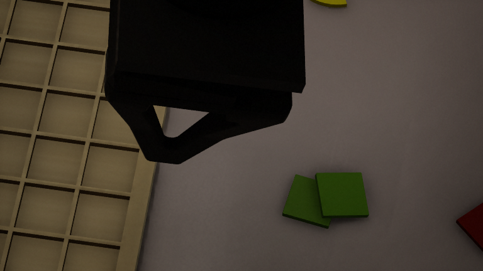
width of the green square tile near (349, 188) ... 0.025 m
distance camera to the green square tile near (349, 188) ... 0.837 m
